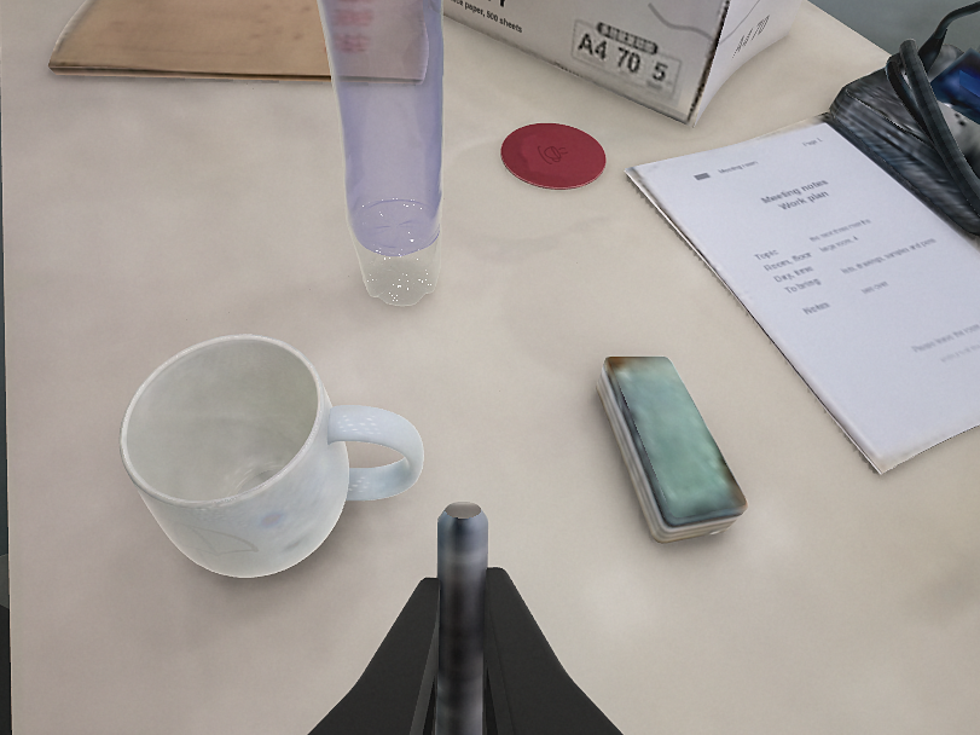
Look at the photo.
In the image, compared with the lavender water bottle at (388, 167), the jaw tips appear lower.
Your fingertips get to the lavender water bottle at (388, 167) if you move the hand 4.4 cm to the left, 4.0 cm up and 26.4 cm forward.
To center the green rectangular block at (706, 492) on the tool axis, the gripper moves 12.0 cm to the right and 11.2 cm down.
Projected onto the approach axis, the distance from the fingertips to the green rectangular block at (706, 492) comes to 18.6 cm.
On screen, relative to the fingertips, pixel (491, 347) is higher.
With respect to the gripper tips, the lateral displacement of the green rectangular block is 12.0 cm to the right.
